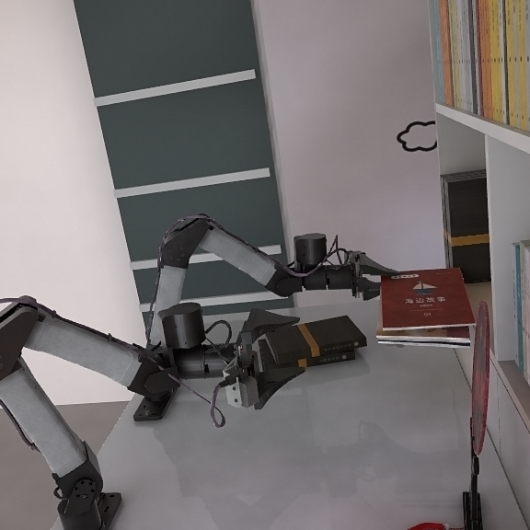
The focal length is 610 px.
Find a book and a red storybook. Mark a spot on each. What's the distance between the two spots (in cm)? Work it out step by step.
Book: at (327, 359), depth ≈ 148.2 cm
Red storybook: at (448, 292), depth ≈ 121.1 cm
Offset across the image ≈ 26.3 cm
Depth offset = 148.2 - 121.1 = 27.1 cm
Straight-line distance = √(offset across the image² + depth offset²) = √(26.3² + 27.1²) = 37.8 cm
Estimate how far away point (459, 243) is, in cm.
130.0
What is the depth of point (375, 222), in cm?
257.5
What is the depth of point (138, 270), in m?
2.811
